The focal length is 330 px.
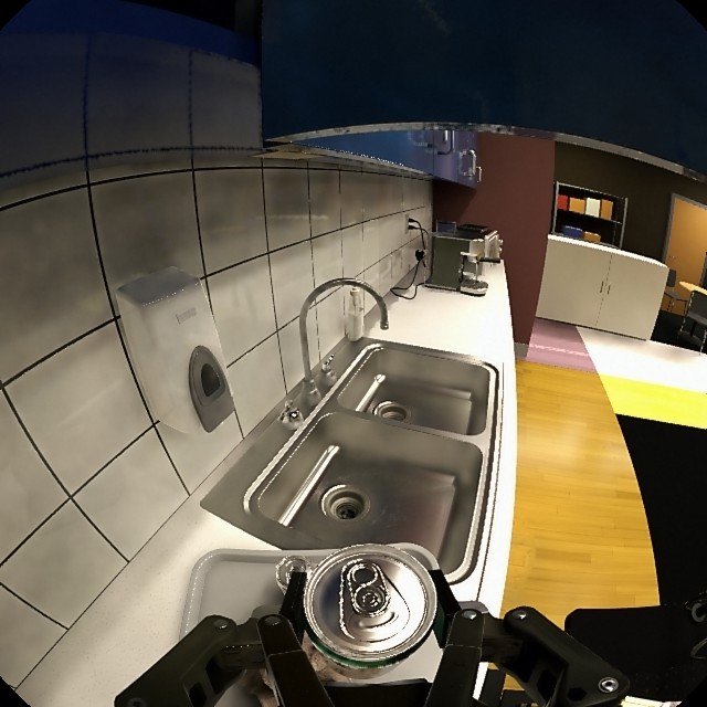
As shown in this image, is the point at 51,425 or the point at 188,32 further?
the point at 51,425

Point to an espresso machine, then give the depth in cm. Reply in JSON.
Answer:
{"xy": [446, 250], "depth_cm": 160.0}

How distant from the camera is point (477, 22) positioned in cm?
7.1

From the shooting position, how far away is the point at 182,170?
44.6 cm

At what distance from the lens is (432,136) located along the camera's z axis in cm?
47.2

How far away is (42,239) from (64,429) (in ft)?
0.849

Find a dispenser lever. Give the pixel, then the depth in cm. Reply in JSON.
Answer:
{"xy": [210, 381], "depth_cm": 47.7}

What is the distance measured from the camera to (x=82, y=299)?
340 millimetres

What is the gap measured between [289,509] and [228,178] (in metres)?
0.732

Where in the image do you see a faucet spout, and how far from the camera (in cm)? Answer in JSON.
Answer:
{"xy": [304, 350], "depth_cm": 81.1}

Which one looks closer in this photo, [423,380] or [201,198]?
[201,198]

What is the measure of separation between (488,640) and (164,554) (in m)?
0.621

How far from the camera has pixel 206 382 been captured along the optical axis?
47.0 centimetres

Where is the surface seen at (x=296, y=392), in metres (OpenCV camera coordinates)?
(-0.163, 0.112, 0.932)

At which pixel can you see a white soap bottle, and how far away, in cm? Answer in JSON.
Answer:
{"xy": [355, 329], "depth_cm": 117.6}

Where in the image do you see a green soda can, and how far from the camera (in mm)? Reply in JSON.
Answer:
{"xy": [340, 602], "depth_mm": 105}

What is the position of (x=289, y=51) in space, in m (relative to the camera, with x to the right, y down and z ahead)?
(-0.029, -0.139, 0.104)

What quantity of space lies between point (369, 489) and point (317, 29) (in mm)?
838

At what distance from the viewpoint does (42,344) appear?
0.952ft

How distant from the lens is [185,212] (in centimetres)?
47.8

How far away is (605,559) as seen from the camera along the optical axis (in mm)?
1045

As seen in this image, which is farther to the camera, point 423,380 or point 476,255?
point 476,255
